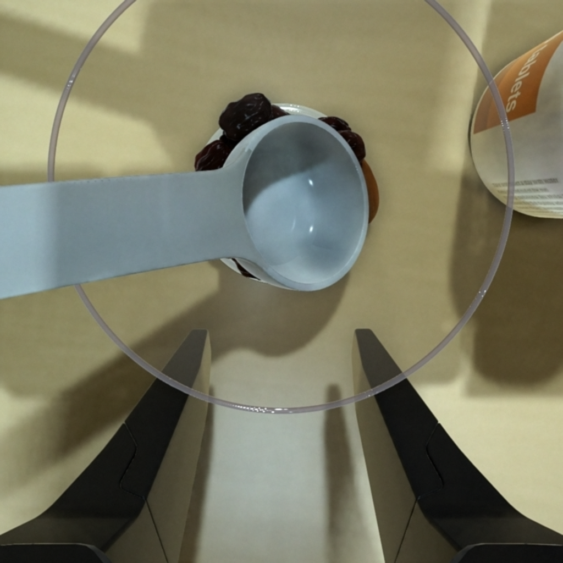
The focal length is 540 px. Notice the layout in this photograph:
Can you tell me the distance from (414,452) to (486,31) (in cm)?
13.0

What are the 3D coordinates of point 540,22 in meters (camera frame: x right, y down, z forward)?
(0.078, -0.078, 0.163)

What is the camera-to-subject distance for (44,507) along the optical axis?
0.185 metres

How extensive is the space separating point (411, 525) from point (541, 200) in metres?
0.090

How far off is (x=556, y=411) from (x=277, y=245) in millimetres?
111

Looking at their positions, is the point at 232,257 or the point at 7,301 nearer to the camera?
the point at 232,257

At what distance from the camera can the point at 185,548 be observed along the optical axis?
7.38 inches

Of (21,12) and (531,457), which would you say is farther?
(531,457)

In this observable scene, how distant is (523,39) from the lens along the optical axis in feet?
0.536

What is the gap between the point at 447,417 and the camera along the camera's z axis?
181mm

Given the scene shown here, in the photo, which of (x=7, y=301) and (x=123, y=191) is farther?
(x=7, y=301)

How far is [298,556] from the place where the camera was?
0.616 ft

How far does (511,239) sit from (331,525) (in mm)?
113

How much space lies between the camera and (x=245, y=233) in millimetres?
124

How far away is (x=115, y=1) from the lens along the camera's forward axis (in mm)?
162

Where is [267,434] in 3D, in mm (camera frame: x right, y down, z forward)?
(-5, 52, 181)

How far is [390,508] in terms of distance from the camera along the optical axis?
4.35 inches

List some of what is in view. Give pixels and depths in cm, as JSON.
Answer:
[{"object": "grey spoon", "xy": [281, 200], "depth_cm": 15.3}]
